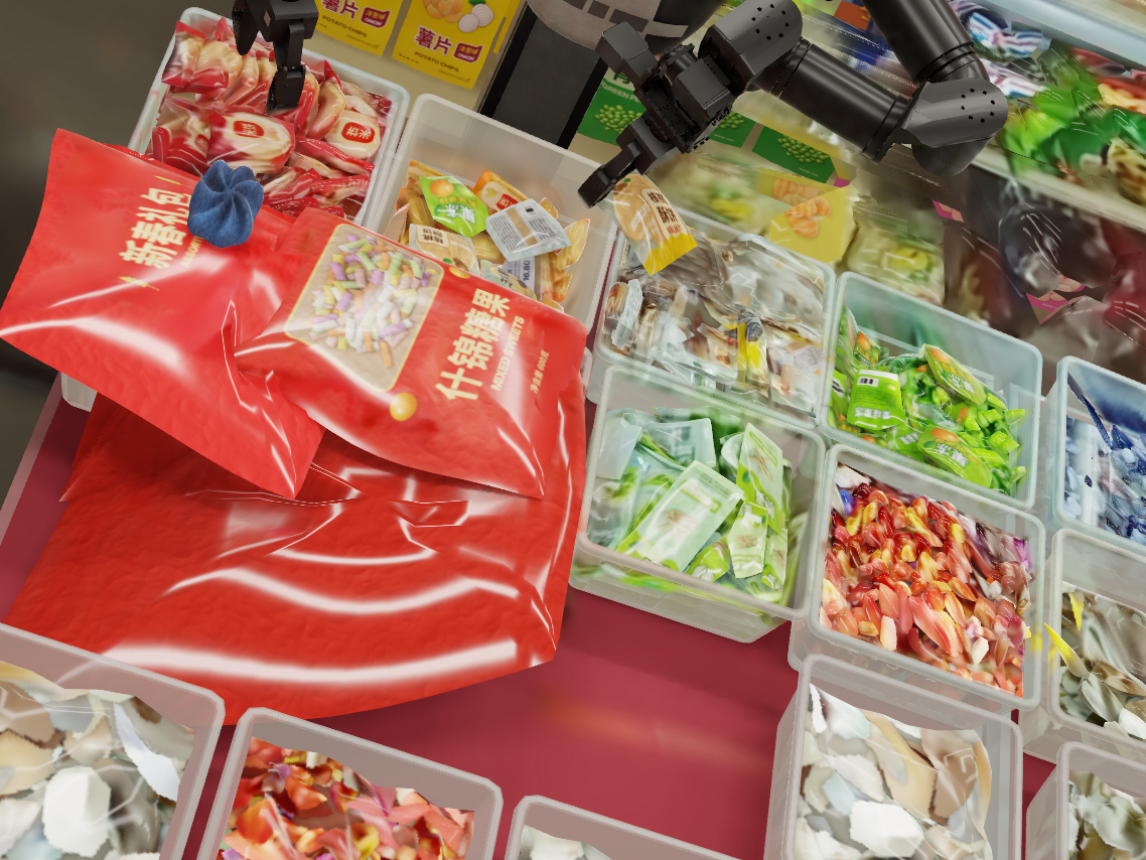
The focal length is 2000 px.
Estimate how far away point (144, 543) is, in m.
2.159
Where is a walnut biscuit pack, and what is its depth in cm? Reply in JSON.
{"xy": [645, 236], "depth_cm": 247.9}
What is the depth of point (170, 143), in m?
2.413
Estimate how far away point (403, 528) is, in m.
2.212
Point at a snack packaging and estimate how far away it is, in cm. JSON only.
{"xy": [698, 360], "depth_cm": 247.4}
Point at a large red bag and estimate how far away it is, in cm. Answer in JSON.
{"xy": [120, 300], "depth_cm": 212.0}
